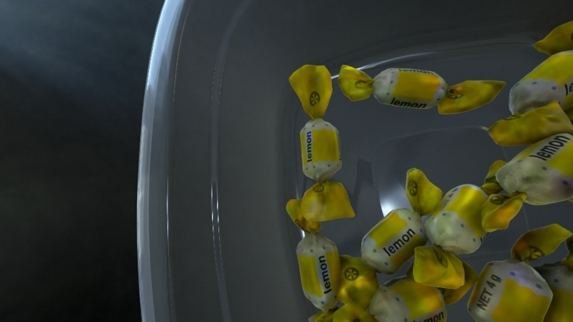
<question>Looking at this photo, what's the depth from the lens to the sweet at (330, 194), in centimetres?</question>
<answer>Looks like 6.9 centimeters.</answer>
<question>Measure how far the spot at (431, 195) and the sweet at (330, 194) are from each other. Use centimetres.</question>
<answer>It comes to 3.5 centimeters.</answer>
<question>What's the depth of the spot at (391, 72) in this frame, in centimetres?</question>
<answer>Depth: 7.1 centimeters.</answer>
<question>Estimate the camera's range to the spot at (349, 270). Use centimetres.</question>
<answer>Approximately 6.9 centimeters.</answer>
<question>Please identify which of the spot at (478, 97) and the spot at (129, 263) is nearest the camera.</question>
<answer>Should be the spot at (478, 97).</answer>
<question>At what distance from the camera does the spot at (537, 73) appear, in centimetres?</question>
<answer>Roughly 6.1 centimeters from the viewpoint.</answer>
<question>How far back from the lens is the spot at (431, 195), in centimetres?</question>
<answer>Depth: 6.3 centimeters.</answer>
